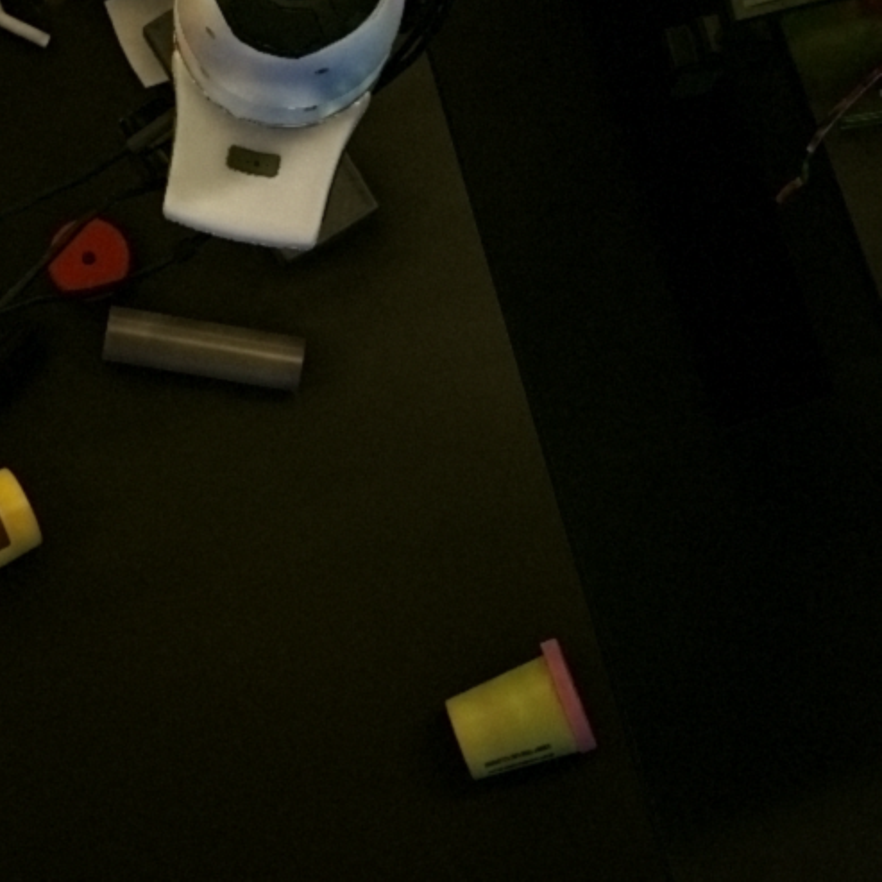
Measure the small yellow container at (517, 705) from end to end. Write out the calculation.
Physical size ≈ 4.9 cm
Edges: (458, 742), (561, 703)
Apparent size = √((561 - 458)² + (742 - 703)²) = 110 px
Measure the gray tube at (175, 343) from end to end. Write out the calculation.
Physical size ≈ 8.9 cm
Edges: (105, 332), (302, 365)
Apparent size = √((302 - 105)² + (365 - 332)²) = 200 px
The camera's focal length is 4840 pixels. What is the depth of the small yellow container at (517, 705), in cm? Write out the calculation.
Depth = focal length · physical size / apparent size = 4840 · 4.9 / 110 = 215.6 cm
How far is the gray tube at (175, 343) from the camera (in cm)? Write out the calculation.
Depth = focal length · physical size / apparent size = 4840 · 8.9 / 200 = 215.4 cm
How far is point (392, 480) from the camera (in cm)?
218.6
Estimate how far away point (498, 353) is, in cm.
219.2
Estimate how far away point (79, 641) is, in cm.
217.7
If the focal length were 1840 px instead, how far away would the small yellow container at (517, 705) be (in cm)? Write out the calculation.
Depth = focal length · physical size / apparent size = 1840 · 4.9 / 110 = 82.0 cm
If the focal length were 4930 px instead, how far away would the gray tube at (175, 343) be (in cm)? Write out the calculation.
Depth = focal length · physical size / apparent size = 4930 · 8.9 / 200 = 219.4 cm
